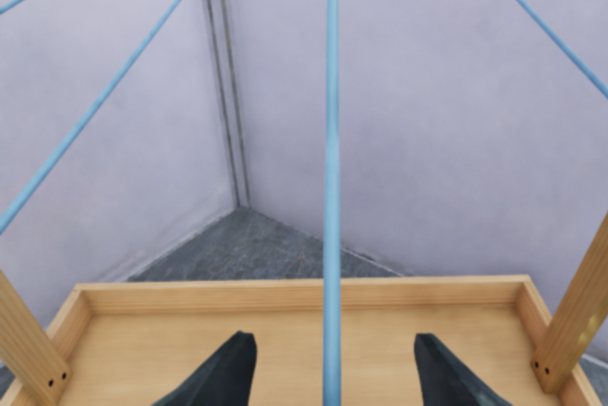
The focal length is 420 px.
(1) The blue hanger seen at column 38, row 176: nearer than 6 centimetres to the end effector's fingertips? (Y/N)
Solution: N
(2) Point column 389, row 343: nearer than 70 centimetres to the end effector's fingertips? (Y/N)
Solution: Y
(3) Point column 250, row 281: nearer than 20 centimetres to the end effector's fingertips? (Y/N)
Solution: N
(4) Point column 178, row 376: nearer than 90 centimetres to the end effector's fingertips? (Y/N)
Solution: Y
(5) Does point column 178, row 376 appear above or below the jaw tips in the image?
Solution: below
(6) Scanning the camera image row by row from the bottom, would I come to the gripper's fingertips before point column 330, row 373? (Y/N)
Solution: N
